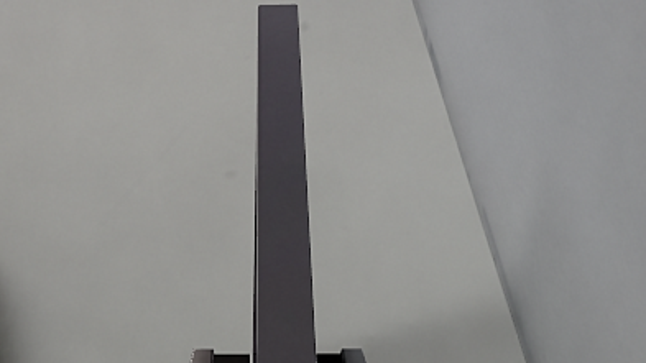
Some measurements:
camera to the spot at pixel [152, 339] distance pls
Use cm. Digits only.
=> 34.4
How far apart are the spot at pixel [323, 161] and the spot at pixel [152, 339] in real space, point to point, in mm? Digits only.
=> 125
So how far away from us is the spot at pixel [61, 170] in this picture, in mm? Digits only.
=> 409
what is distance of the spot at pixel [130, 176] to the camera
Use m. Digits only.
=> 0.405
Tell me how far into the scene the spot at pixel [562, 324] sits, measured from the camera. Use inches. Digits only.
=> 11.4
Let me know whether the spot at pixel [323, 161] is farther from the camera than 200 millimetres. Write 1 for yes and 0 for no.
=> 1
